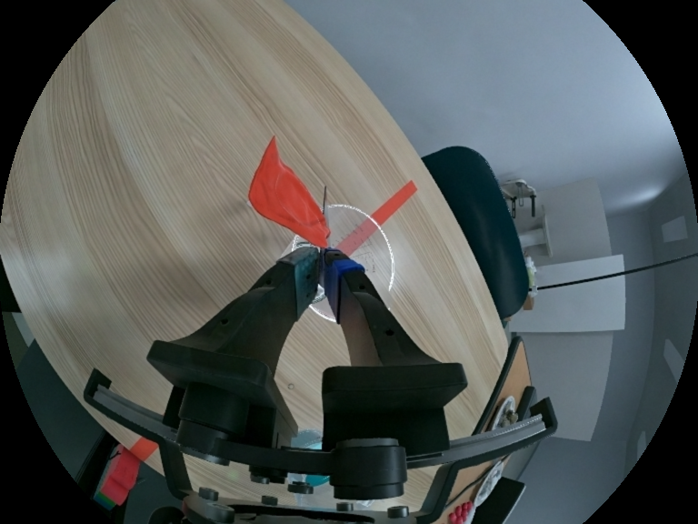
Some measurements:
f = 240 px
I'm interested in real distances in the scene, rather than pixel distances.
Question: For the log: distance between the point at (137, 402) and the point at (144, 146)?
Answer: approximately 0.260 m

Question: For the log: distance between the point at (108, 335) and the point at (502, 372)?
Answer: approximately 0.799 m

Question: For the log: distance between the point at (204, 278) and the point at (523, 351)?
Answer: approximately 0.861 m

Question: Has the point at (523, 351) got more than 0.3 m of space between it and the camera?
Answer: yes

